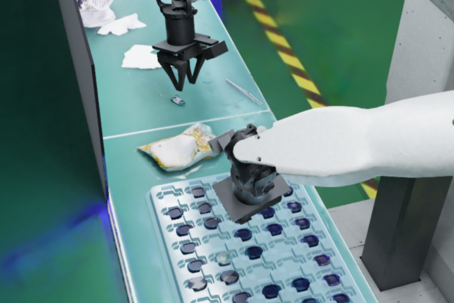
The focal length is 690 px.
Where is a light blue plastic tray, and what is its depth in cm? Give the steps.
Position in the image: (275, 259)
Opposite edges: (175, 300), (339, 253)
Span in pixels = √((339 - 175)² + (300 - 253)²) = 171 px
Real span ≈ 28.6 cm
Depth = focal length · real span / span in pixels = 690 · 28.6 / 171 = 115.4 cm
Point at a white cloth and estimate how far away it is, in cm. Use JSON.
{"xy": [132, 57], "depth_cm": 160.9}
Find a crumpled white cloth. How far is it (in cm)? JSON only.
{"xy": [123, 24], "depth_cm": 170.0}
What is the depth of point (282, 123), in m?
0.895
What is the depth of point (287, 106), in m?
2.797
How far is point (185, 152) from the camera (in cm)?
131.3
